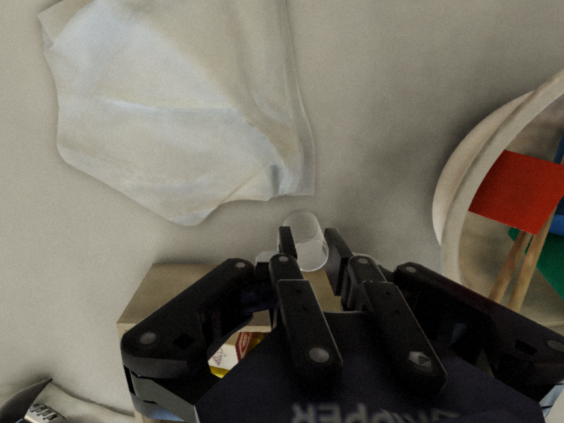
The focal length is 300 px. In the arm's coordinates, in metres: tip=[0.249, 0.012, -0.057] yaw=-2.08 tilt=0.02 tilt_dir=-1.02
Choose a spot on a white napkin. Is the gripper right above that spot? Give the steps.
White napkin: pixel (227, 126)
Spot straight below the gripper: (299, 224)
Error right in the image ≈ -0.046 m
Error up in the image ≈ 0.059 m
Image right, in the arm's axes = (cos(yaw), sin(yaw)) = (cos(-2.08), sin(-2.08)) = (-0.487, -0.873)
Image up, in the arm's axes = (-sin(yaw), cos(yaw)) = (0.873, -0.487)
Move = error right · image right + error up · image up = -0.046 · (-0.487, -0.873) + 0.059 · (0.873, -0.487) = (0.074, 0.011) m
Target = tip + move = (0.249, 0.012) + (0.074, 0.011) = (0.323, 0.023) m
Distance to move = √(0.074² + 0.011²) = 0.075 m
Lined up (within 0.02 m)? 0.075 ≥ 0.02, so no
